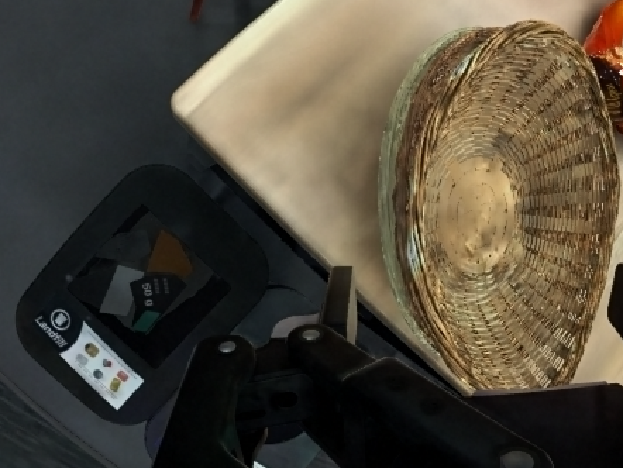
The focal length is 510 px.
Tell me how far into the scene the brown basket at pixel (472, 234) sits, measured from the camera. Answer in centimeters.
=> 32.7 cm
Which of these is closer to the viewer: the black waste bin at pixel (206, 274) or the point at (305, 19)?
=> the point at (305, 19)
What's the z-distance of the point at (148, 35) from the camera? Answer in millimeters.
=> 1222 mm
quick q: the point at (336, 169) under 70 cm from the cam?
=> yes
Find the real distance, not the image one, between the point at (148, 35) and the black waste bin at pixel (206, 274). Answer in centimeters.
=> 64.6 cm
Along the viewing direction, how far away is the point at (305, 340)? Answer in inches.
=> 4.4 in
